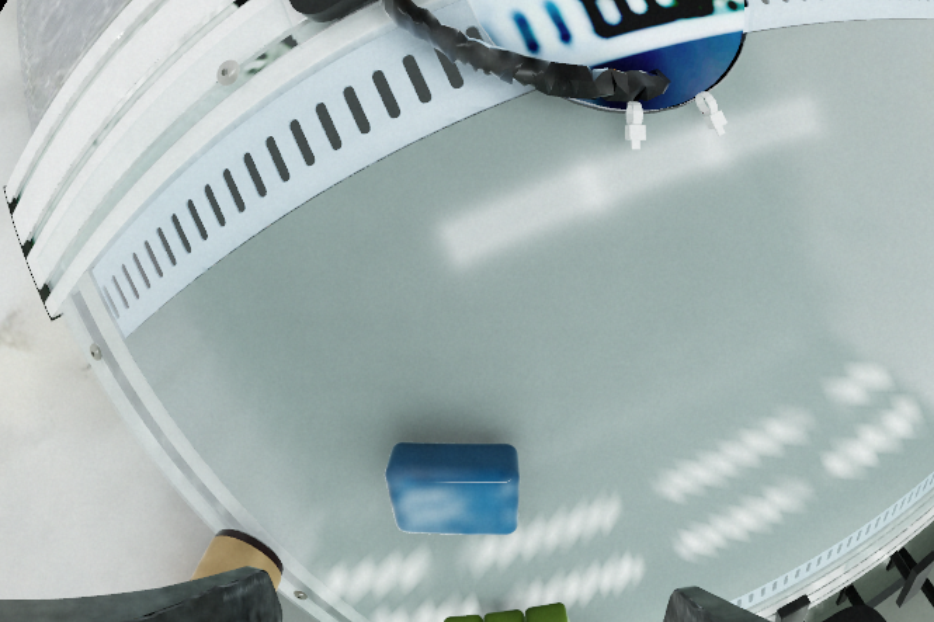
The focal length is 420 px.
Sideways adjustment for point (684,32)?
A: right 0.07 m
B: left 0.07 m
A: right 0.07 m
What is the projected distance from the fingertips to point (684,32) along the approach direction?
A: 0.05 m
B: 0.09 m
A: 0.05 m
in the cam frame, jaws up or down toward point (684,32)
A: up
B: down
A: up
